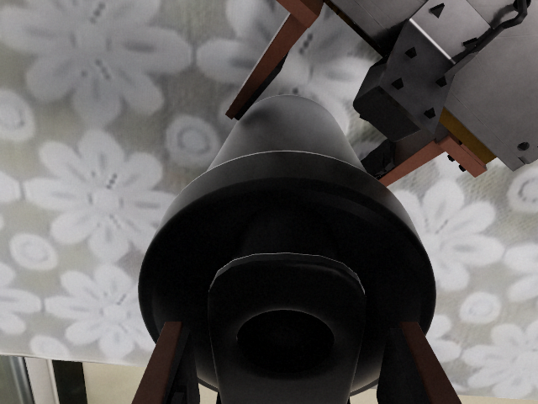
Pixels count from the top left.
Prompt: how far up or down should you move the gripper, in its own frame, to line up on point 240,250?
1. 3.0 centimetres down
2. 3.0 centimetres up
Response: 2. 3.0 centimetres up

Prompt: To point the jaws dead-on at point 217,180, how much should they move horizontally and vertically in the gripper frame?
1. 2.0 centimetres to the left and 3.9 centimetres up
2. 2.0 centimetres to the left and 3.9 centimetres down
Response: 1. 2.0 centimetres to the left and 3.9 centimetres up

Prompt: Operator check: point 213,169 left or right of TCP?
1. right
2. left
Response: 2. left

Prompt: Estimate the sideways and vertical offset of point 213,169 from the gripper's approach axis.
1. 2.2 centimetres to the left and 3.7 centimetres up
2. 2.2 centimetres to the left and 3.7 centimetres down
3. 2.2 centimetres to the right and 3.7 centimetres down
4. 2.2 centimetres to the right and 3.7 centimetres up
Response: 1. 2.2 centimetres to the left and 3.7 centimetres up

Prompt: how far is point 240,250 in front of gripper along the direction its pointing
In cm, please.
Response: 0.7 centimetres.

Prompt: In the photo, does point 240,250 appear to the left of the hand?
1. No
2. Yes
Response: 2. Yes

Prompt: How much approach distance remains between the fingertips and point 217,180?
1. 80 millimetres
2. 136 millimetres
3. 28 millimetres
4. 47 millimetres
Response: 3. 28 millimetres

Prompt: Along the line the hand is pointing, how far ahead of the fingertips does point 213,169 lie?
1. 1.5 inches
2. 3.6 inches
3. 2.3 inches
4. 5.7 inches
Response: 1. 1.5 inches

